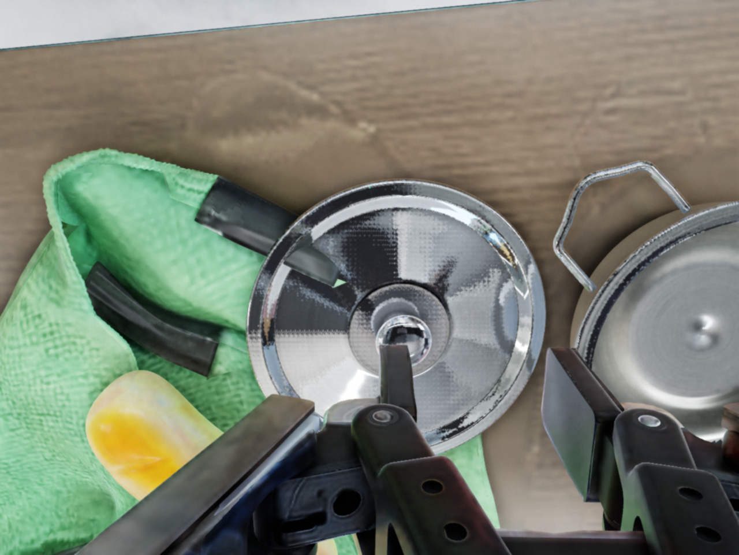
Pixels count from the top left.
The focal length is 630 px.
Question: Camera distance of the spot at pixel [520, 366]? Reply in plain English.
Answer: Somewhere near 21.4 cm.

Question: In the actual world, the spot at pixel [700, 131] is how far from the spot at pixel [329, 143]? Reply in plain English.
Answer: Roughly 11.4 cm in a straight line.

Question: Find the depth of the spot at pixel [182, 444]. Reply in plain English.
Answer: Its depth is about 19.6 cm.

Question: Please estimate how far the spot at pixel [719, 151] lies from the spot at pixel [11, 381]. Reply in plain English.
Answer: 23.8 cm or so.

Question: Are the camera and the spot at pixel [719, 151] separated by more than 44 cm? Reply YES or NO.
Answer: NO

